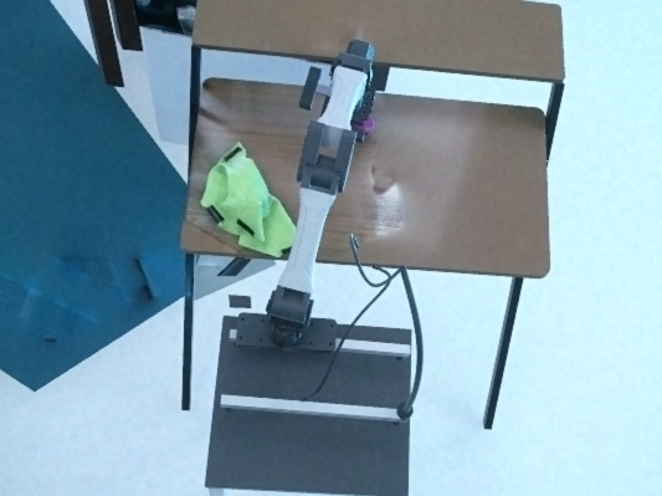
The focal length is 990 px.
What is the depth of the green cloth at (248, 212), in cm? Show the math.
Real span ≈ 25.4 cm
Opposite edges: (214, 165), (280, 256)
Span in the image = sqrt((280 - 214)^2 + (256 - 165)^2) = 112 px
Distance from the camera = focal length * real span / span in the image = 990 * 25.4 / 112 = 224.5 cm
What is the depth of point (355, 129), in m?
2.145
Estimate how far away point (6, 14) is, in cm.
309.0
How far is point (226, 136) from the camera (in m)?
2.194
